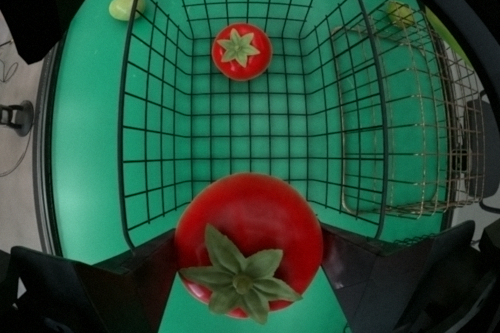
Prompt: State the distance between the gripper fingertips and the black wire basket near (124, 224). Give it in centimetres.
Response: 10.7

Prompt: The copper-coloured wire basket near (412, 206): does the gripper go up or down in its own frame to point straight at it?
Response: down

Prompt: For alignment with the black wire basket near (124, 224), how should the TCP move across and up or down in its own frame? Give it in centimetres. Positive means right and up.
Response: -9.4, -2.0

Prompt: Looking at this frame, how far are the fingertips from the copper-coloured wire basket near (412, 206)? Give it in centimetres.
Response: 28.3

